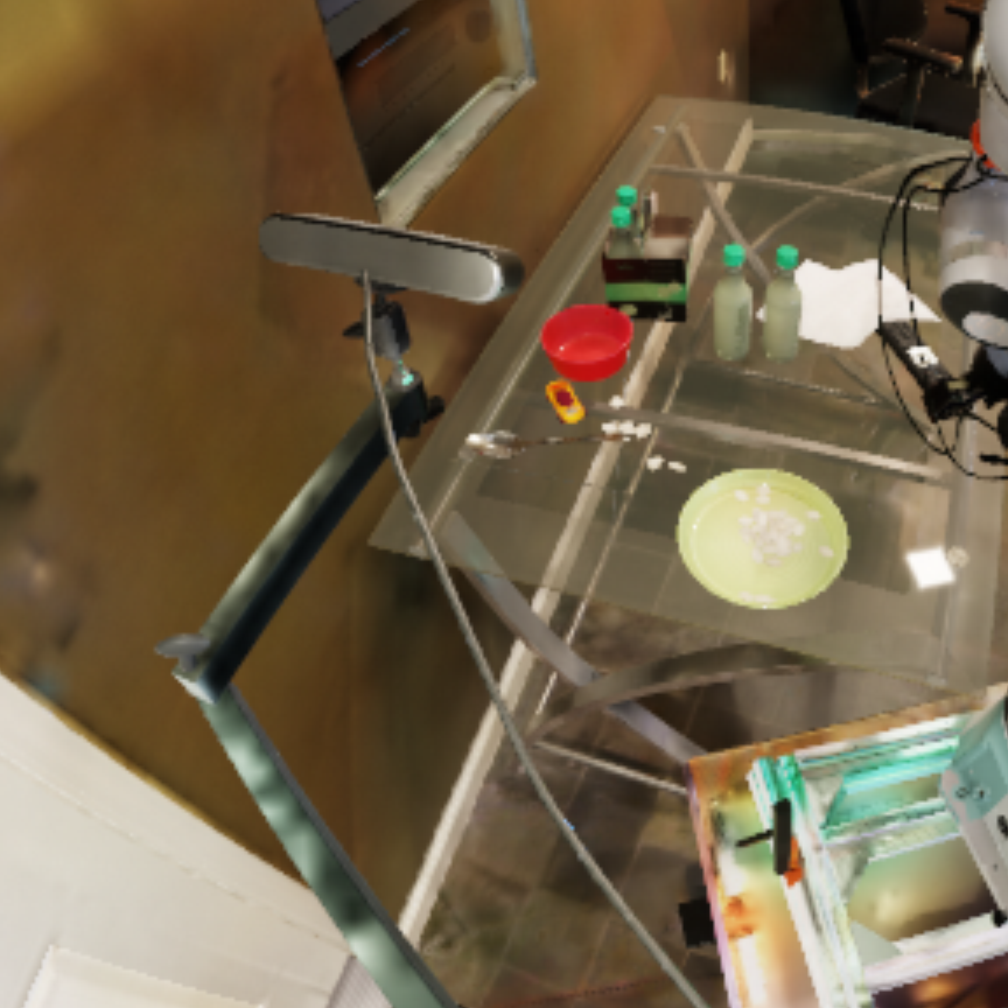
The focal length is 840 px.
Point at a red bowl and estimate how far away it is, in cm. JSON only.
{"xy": [572, 348], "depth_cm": 110.6}
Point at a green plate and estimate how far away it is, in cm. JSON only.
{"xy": [719, 523], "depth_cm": 92.4}
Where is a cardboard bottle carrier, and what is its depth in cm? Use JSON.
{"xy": [638, 292], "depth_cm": 108.2}
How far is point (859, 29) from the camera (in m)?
1.881
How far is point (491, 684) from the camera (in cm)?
35.3
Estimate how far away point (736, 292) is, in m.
0.970
